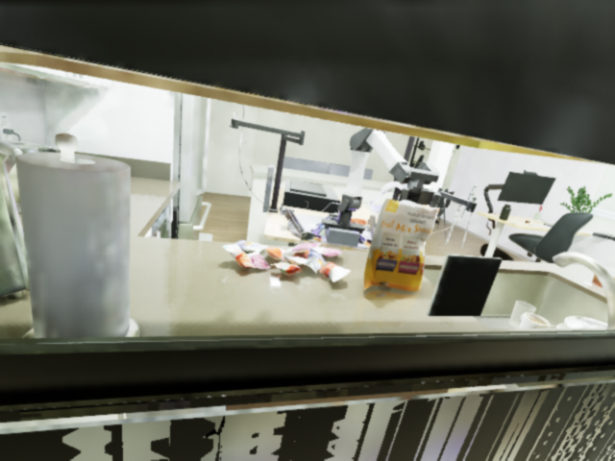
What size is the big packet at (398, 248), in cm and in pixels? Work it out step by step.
Physical size: about 26.4 cm
Edges: (390, 287), (410, 200)
Size in the image = sqrt((410 - 390)^2 + (287 - 200)^2) = 89 px
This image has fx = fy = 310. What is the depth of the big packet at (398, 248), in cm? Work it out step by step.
Distance from the camera = focal length * physical size / size in the image = 310 * 26.4 / 89 = 92.0 cm
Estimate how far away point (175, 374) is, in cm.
43.0
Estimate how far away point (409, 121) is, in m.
0.383
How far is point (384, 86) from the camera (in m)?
0.362
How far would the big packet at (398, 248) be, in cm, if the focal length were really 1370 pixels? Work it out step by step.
Distance from the camera = focal length * physical size / size in the image = 1370 * 26.4 / 89 = 406.4 cm
